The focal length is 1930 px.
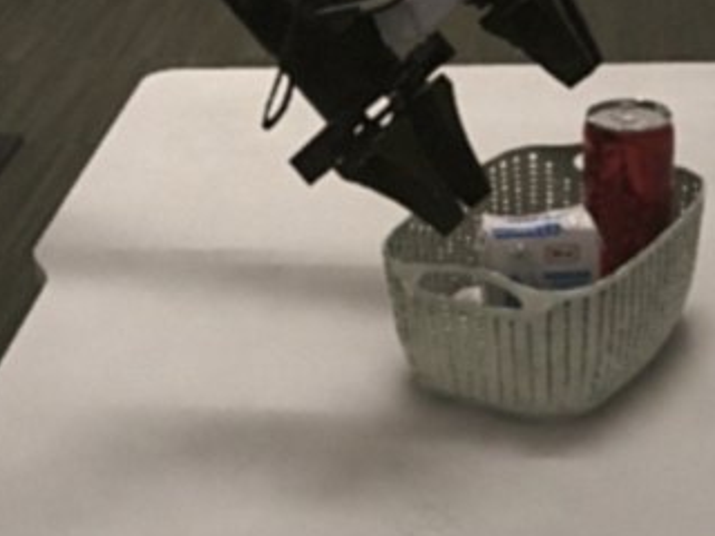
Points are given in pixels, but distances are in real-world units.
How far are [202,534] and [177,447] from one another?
0.097m

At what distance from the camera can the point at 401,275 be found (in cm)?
115.5

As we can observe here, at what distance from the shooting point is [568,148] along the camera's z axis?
130.2cm

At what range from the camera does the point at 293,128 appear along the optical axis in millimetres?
1624

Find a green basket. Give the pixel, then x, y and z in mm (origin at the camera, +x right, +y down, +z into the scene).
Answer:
(450, 365), at (55, 58, 1168)

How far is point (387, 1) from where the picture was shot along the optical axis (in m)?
1.017

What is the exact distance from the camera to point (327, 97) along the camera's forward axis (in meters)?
1.078

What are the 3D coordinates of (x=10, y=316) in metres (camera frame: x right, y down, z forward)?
(-0.544, 0.075, 3.021)

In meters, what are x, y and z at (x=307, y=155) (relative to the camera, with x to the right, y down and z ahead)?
(-0.027, -0.061, 1.048)

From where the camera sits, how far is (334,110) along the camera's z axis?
1.081 meters

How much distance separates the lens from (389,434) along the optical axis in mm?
1157

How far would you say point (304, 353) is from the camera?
1254 mm
